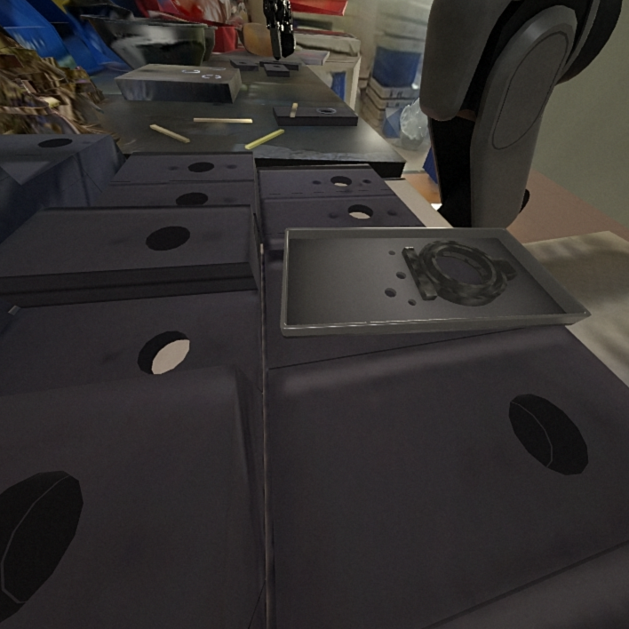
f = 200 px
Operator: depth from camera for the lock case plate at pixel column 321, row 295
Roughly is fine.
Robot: 3 inches
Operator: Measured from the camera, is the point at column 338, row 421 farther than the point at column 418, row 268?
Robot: no
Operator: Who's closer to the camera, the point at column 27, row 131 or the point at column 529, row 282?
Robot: the point at column 529, row 282
